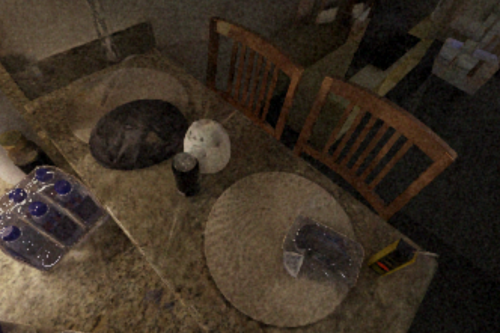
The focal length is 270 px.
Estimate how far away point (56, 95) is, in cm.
89.5
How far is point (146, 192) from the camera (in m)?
0.72
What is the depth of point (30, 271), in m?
0.68
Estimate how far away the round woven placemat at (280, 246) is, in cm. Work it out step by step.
Physical span ≈ 37.1 cm
Edge pixels: (280, 171), (280, 326)
Apparent span = 326 - 171 = 155 px
Depth = focal length * physical span / apparent span = 270 * 37.1 / 155 = 64.6 cm
